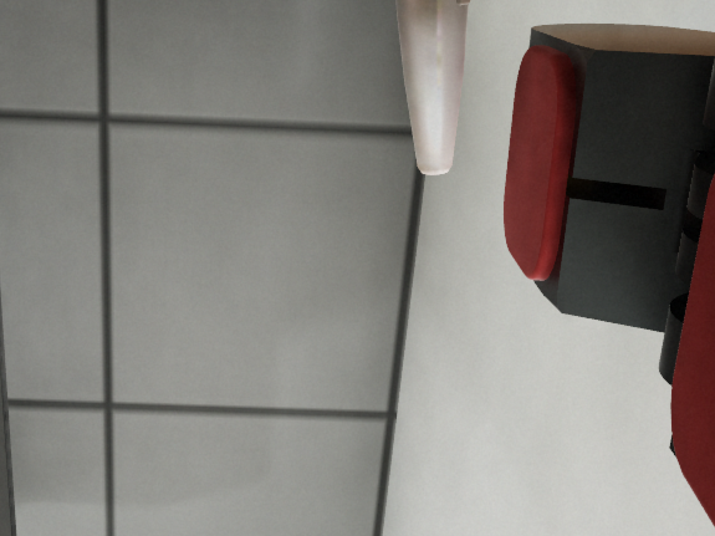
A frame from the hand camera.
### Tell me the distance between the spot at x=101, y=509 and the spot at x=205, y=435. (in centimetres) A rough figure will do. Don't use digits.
sixteen centimetres

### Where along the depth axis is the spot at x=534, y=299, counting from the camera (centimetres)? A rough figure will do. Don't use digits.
sixty centimetres

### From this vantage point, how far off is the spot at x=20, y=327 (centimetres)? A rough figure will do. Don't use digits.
ninety-four centimetres

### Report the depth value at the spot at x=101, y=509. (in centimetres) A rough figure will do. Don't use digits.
one hundred three centimetres

